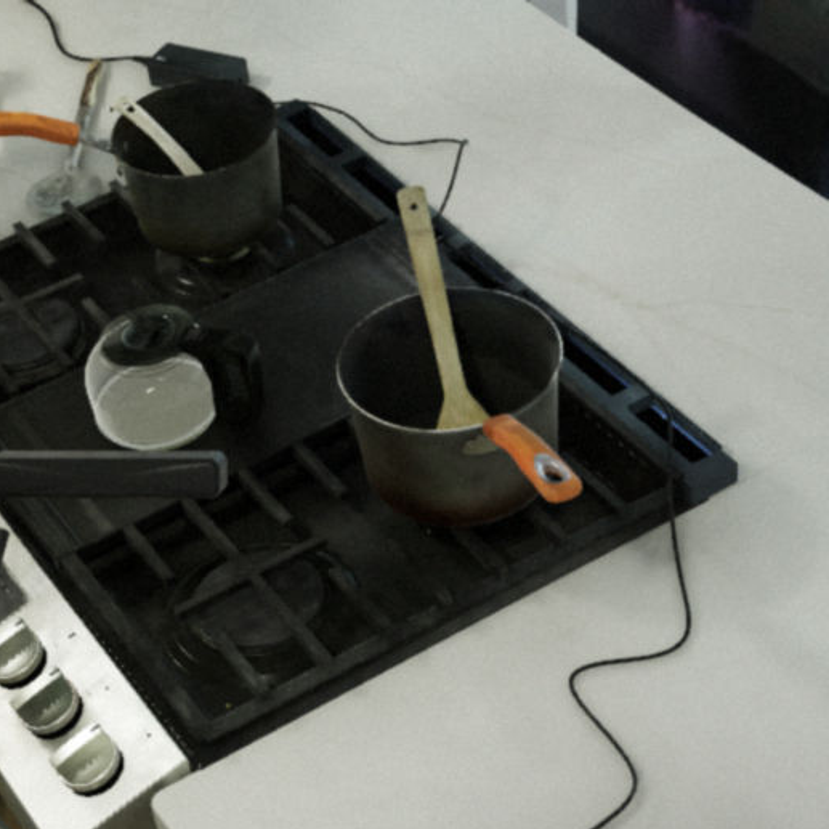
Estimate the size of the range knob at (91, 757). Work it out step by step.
True size ≈ 5.3 cm
Endpoints: (61, 780), (113, 741)
Size in pixels = √((113 − 61)² + (780 − 741)²) = 65 px
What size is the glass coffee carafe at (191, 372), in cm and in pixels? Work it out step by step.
True size ≈ 16.3 cm
Endpoints: (86, 388), (259, 362)
Size in pixels = √((259 − 86)² + (388 − 362)²) = 175 px
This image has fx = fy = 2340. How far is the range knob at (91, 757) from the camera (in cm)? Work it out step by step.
Depth = focal length × true size ÷ size in pixels = 2340 × 5.3 ÷ 65 = 190.8 cm
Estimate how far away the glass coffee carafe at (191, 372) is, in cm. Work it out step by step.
Depth = focal length × true size ÷ size in pixels = 2340 × 16.3 ÷ 175 = 218.0 cm
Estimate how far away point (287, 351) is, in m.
2.254
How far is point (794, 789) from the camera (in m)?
1.799
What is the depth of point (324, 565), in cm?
208.3
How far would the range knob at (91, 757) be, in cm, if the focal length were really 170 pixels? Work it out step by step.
Depth = focal length × true size ÷ size in pixels = 170 × 5.3 ÷ 65 = 13.9 cm
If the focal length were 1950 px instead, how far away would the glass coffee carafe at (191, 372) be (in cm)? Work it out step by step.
Depth = focal length × true size ÷ size in pixels = 1950 × 16.3 ÷ 175 = 181.6 cm
